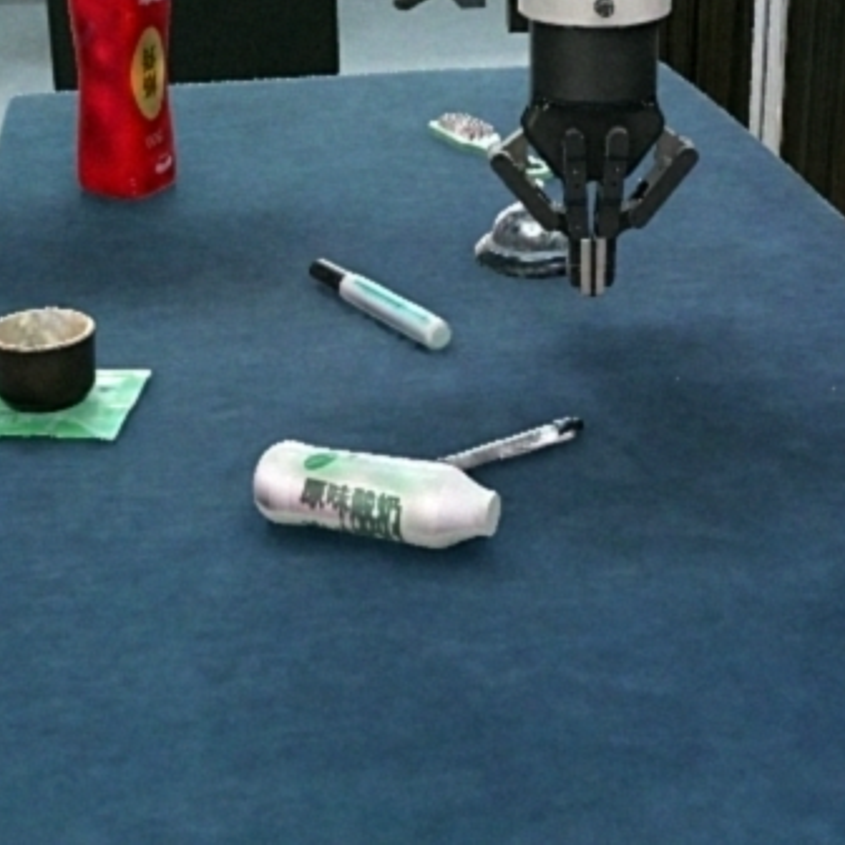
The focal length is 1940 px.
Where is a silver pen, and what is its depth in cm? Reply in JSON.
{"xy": [496, 451], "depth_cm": 101.7}
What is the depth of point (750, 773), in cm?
75.8
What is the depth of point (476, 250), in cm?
130.8
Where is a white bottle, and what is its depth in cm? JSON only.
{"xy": [428, 491], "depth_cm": 91.2}
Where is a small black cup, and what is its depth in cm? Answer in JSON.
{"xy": [46, 368], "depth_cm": 105.1}
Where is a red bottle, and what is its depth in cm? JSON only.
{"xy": [121, 144], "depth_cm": 142.4}
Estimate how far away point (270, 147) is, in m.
1.56
